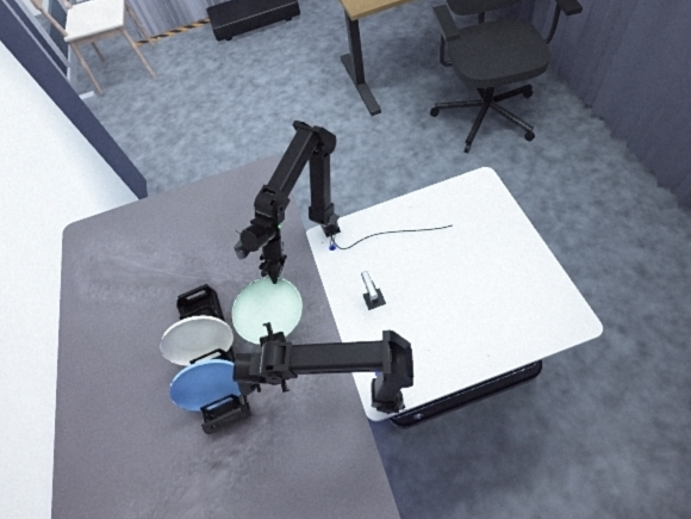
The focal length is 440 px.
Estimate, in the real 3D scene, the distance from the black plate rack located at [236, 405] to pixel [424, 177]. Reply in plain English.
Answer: They're about 1.76 m apart.
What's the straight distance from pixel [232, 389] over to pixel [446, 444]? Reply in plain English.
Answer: 1.03 m
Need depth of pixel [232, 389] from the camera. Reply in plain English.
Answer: Maybe 1.27 m.
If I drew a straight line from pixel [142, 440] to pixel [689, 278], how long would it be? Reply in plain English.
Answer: My estimate is 2.37 m.
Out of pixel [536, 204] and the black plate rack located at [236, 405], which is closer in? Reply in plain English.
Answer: The closer one is the black plate rack located at [236, 405].
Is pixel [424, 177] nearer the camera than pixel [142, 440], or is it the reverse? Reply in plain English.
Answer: Pretty sure it's pixel [142, 440].
